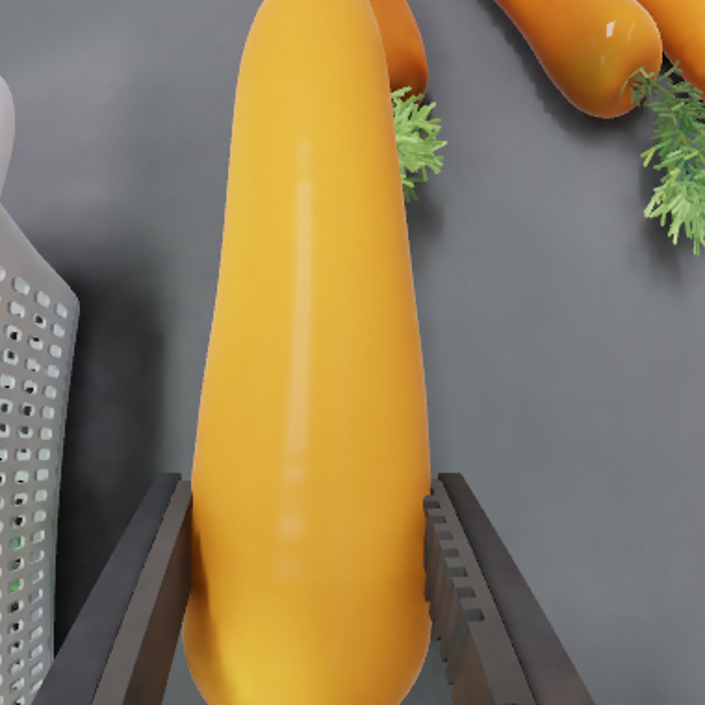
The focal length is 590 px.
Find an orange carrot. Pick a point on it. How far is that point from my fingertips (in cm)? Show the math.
Where the fingertips would meet: pixel (309, 511), depth ≈ 9.1 cm
Orange carrot: pixel (268, 540), depth ≈ 7.5 cm
Ahead = object depth - fingertip depth = 7.5 - 9.1 = -1.6 cm
Right of the fingertips ≈ -0.6 cm
Down from the fingertips ≈ 0.1 cm
Straight-line distance = √(ahead² + right² + down²) = √((-1.6)² + (-0.6)² + 0.1²) = 1.7 cm
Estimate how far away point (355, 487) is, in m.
0.08
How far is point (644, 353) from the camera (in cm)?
17.8
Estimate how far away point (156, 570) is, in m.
0.07
